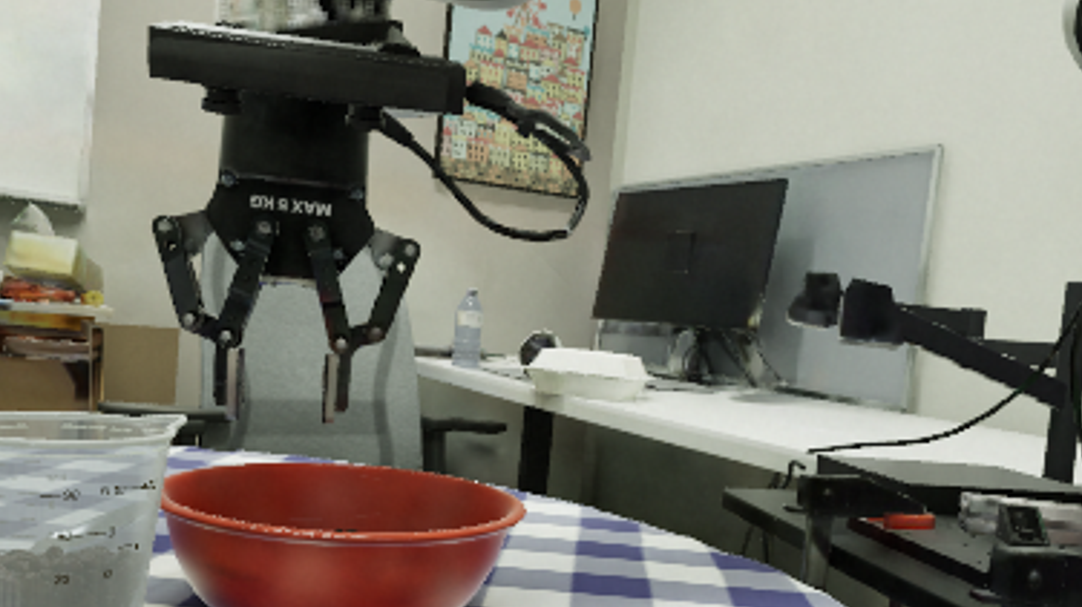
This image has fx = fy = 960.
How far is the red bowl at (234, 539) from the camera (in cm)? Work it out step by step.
Actual size: about 12.8 cm
Edges: (175, 556), (497, 556)
Size in pixels = 497 - 175 = 322 px
Depth = focal length * actual size / size in pixels = 960 * 12.8 / 322 = 38.2 cm
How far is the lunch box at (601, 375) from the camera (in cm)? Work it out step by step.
Actual size: about 22.8 cm
Edges: (518, 367), (647, 380)
Size in pixels = sqrt((647 - 518)^2 + (380 - 367)^2) = 130 px
Depth = focal length * actual size / size in pixels = 960 * 22.8 / 130 = 168.4 cm
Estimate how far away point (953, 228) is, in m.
1.92
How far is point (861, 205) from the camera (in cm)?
210.7
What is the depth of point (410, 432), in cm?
204.6
